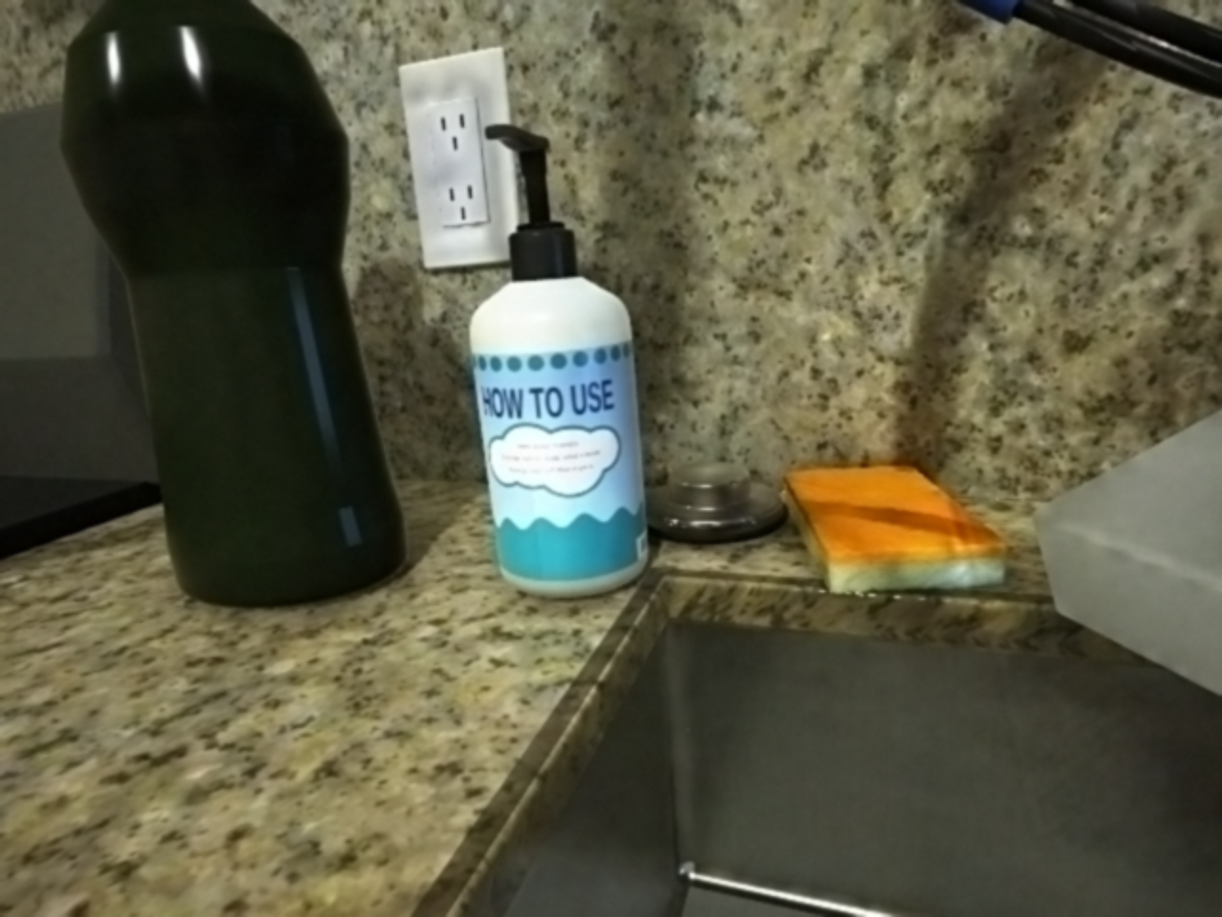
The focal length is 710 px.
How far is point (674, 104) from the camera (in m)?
0.37
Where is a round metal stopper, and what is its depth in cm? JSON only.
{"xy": [688, 499], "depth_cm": 35.9}
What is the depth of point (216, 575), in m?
0.30
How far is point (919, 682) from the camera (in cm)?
28.2
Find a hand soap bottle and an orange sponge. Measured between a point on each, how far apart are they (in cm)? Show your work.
Hand soap bottle: at (545, 383), depth ≈ 26.9 cm
Orange sponge: at (848, 541), depth ≈ 28.8 cm
Difference across the image ≈ 13.7 cm
Depth difference = 28.8 − 26.9 = 1.9 cm
Distance = √(difference across the image² + depth difference²) = √(13.7² + 1.9²) = 13.8 cm
